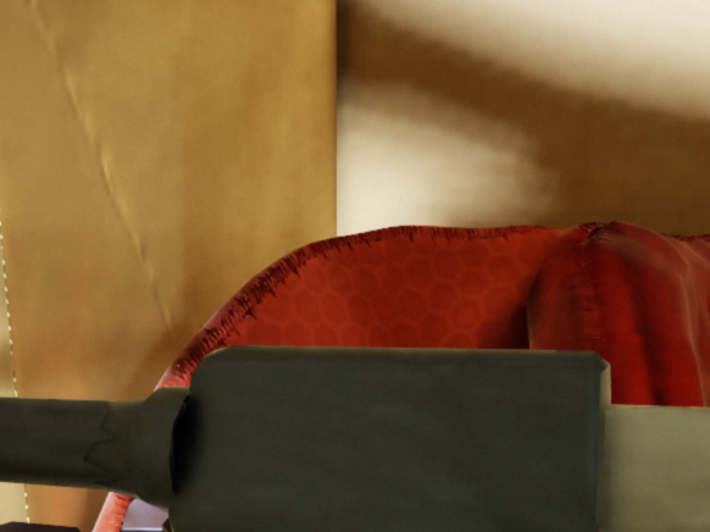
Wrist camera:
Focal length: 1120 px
Q1. depth of point <615, 238>
A1. The depth is 18.8 cm.

Q2. depth of point <243, 143>
A2. The depth is 25.8 cm.

Q3. depth of point <232, 405>
A3. The depth is 7.4 cm.

Q4. depth of point <438, 10>
A4. The depth is 36.0 cm.

Q5. depth of point <372, 481>
A5. The depth is 6.9 cm.

Q6. depth of point <493, 105>
A6. The depth is 36.6 cm.

Q7. Range to point <377, 295>?
A7. Around 18.2 cm.

Q8. I want to know how far point <615, 238> is from point <438, 10>.
A8. 19.0 cm or so.

